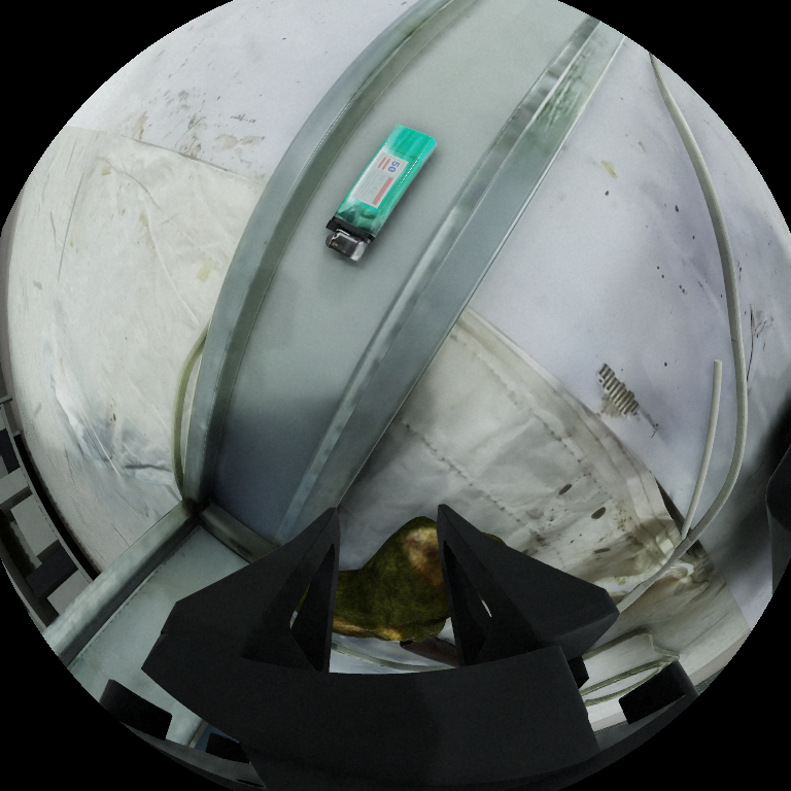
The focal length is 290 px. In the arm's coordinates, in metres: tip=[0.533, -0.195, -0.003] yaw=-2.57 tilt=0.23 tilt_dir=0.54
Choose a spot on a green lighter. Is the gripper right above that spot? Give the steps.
Green lighter: pixel (402, 140)
Spot straight below the gripper: (412, 442)
Error right in the image ≈ -0.001 m
Error up in the image ≈ 0.170 m
Image right, in the arm's axes = (cos(yaw), sin(yaw)) = (cos(-2.57), sin(-2.57)) = (-0.841, -0.541)
Image up, in the arm's axes = (-sin(yaw), cos(yaw)) = (0.541, -0.841)
Move = error right × image right + error up × image up = -0.001 × (-0.841, -0.541) + 0.170 × (0.541, -0.841) = (0.093, -0.142) m
Goal = tip + move = (0.533, -0.195) + (0.093, -0.142) = (0.626, -0.337) m
Length of the move = √(0.093² + (-0.142)²) = 0.170 m
Lined up (within 0.02 m)? 0.170 ≥ 0.02, so no
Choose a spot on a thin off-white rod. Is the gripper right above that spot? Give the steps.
Thin off-white rod: pixel (708, 447)
Spot straight below the gripper: (412, 442)
Error right in the image ≈ 0.227 m
Error up in the image ≈ 0.002 m
Image right, in the arm's axes = (cos(yaw), sin(yaw)) = (cos(-2.57), sin(-2.57)) = (-0.841, -0.541)
Image up, in the arm's axes = (-sin(yaw), cos(yaw)) = (0.541, -0.841)
Move = error right × image right + error up × image up = 0.227 × (-0.841, -0.541) + 0.002 × (0.541, -0.841) = (-0.190, -0.124) m
Goal = tip + move = (0.533, -0.195) + (-0.190, -0.124) = (0.343, -0.319) m
Length of the move = √((-0.190)² + (-0.124)²) = 0.227 m
Lined up (within 0.02 m)? 0.227 ≥ 0.02, so no
